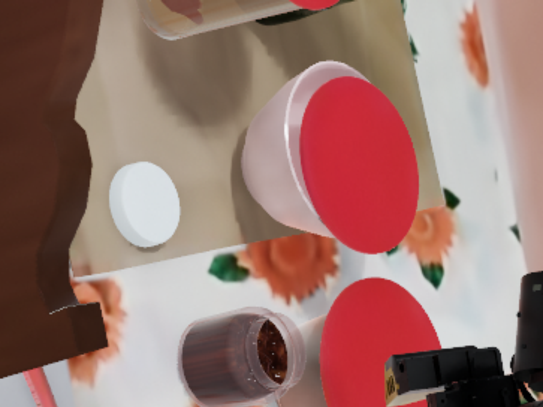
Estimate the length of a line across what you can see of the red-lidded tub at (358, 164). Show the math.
Real size ≈ 12.5 cm
Edge pixels: (337, 78), (381, 252)
Apparent size = √((381 - 337)² + (252 - 78)²) = 179 px
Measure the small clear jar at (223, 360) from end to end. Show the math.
Real size ≈ 8.7 cm
Edge pixels: (178, 368), (304, 347)
Apparent size = √((304 - 178)² + (368 - 347)²) = 128 px
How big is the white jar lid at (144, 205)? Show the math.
Real size ≈ 5.6 cm
Edge pixels: (134, 163), (154, 245)
Apparent size = √((154 - 134)² + (245 - 163)²) = 84 px
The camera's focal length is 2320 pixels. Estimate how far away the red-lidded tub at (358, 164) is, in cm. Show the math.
Depth = focal length × real size / apparent size = 2320 × 12.5 / 179 = 162.0 cm
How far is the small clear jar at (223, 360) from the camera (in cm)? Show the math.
Depth = focal length × real size / apparent size = 2320 × 8.7 / 128 = 157.7 cm
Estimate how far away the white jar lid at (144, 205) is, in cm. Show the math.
Depth = focal length × real size / apparent size = 2320 × 5.6 / 84 = 154.7 cm
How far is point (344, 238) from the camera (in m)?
1.60
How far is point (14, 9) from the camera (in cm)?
114.0
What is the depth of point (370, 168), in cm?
163.5
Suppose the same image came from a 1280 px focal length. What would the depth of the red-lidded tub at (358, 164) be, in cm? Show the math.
Depth = focal length × real size / apparent size = 1280 × 12.5 / 179 = 89.4 cm
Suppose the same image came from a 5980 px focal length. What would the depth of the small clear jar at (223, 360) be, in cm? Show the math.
Depth = focal length × real size / apparent size = 5980 × 8.7 / 128 = 406.5 cm
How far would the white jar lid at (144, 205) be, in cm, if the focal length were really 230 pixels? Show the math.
Depth = focal length × real size / apparent size = 230 × 5.6 / 84 = 15.3 cm
